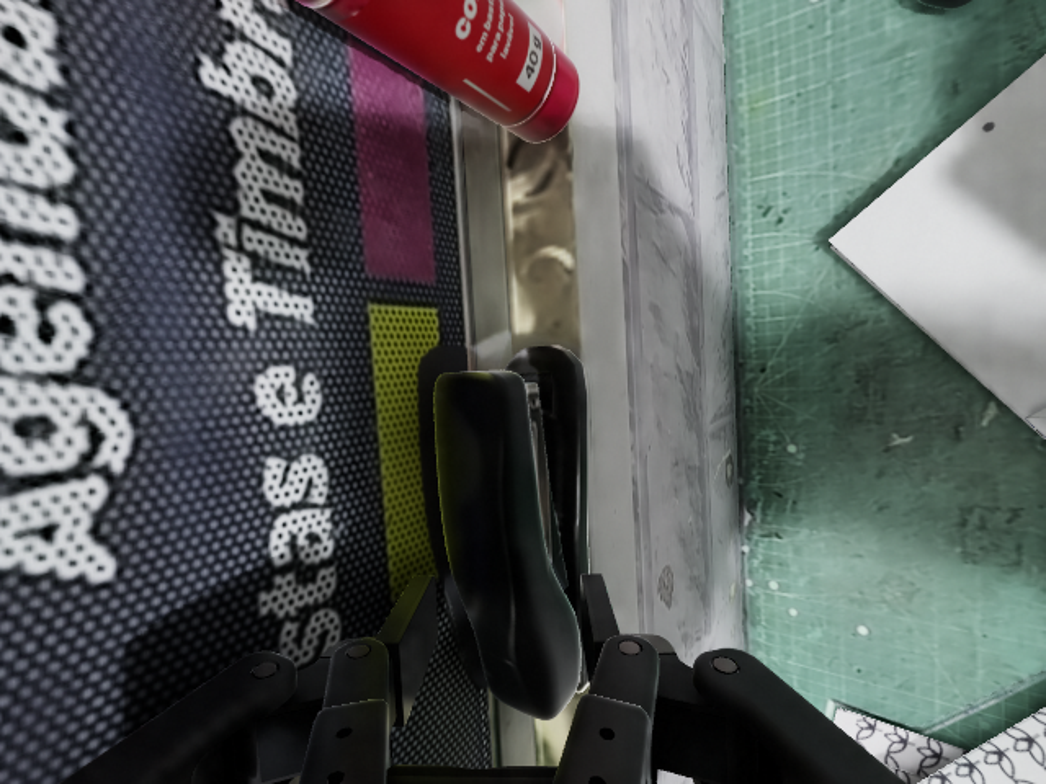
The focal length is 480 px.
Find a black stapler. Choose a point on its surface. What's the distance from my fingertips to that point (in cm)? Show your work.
Where the fingertips would meet: pixel (509, 601), depth ≈ 15.2 cm
Black stapler: pixel (491, 474), depth ≈ 13.6 cm
Forward = object depth − fingertip depth = 13.6 − 15.2 = -1.6 cm
Right of the fingertips ≈ -0.5 cm
Down from the fingertips ≈ -4.3 cm
Straight-line distance = √(forward² + right² + down²) = √((-1.6)² + (-0.5)² + (-4.3)²) = 4.6 cm
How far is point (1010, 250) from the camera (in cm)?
26.7
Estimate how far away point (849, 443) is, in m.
0.330
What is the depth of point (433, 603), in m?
0.149
